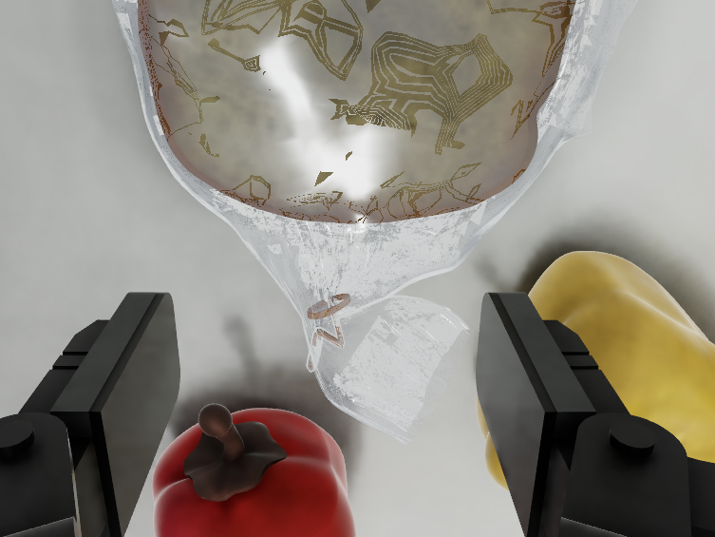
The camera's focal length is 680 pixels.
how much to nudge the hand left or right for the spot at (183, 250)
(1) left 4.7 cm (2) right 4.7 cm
1
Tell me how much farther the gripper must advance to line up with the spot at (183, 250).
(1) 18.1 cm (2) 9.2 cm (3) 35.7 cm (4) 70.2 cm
2
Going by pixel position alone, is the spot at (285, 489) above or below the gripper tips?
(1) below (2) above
1
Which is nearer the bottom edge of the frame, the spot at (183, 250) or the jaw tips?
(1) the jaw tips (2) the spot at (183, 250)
1
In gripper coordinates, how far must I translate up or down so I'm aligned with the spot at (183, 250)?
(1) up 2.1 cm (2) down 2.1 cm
2
